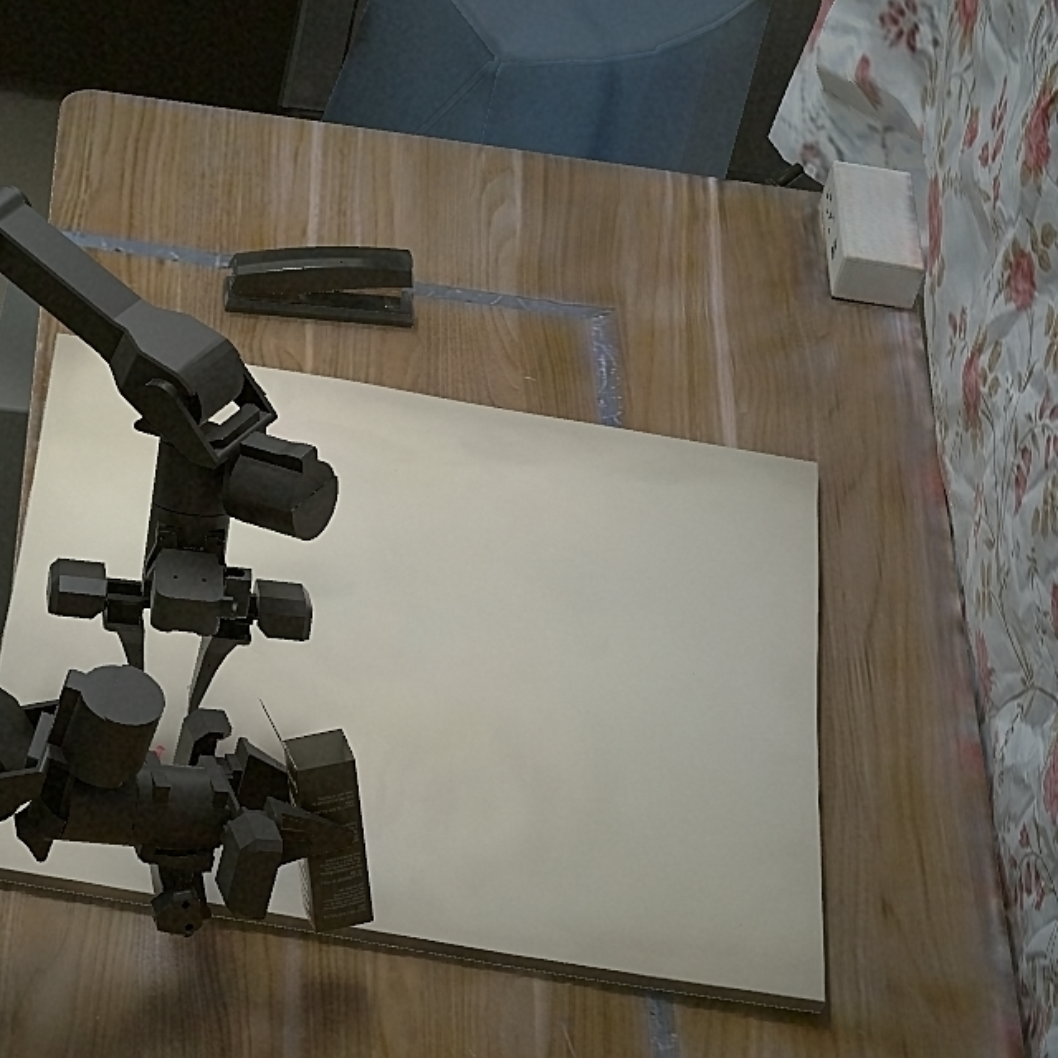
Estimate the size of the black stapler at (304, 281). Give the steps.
True size: about 14.5 cm
Edge pixels: (226, 276), (403, 288)
Size in pixels = sqrt((403 - 226)^2 + (288 - 276)^2) = 177 px
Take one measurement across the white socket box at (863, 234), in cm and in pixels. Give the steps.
True size: about 8.0 cm
Edge pixels: (825, 239), (918, 229)
Size in pixels = sqrt((918 - 825)^2 + (239 - 229)^2) = 94 px
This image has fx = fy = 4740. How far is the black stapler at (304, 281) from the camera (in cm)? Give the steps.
Depth = focal length * true size / size in pixels = 4740 * 14.5 / 177 = 388.3 cm
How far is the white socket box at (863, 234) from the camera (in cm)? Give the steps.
Depth = focal length * true size / size in pixels = 4740 * 8.0 / 94 = 403.4 cm
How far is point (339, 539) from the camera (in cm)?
362.8
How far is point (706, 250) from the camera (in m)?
4.013
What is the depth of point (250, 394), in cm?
333.1
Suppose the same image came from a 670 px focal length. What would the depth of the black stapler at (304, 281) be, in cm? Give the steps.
Depth = focal length * true size / size in pixels = 670 * 14.5 / 177 = 54.9 cm
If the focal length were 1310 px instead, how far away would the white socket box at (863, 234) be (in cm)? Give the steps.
Depth = focal length * true size / size in pixels = 1310 * 8.0 / 94 = 111.5 cm
